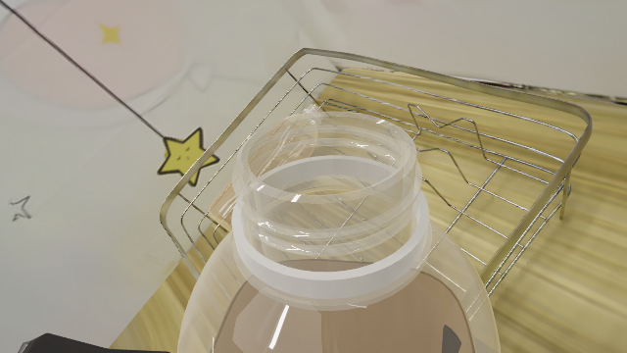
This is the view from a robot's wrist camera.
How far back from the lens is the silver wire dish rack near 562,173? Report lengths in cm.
25.1
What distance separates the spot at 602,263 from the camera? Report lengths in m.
0.305
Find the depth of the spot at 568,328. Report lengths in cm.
29.1
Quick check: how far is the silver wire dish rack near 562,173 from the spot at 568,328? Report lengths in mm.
130
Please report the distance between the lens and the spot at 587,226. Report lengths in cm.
32.8
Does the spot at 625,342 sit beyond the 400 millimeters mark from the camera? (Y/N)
N
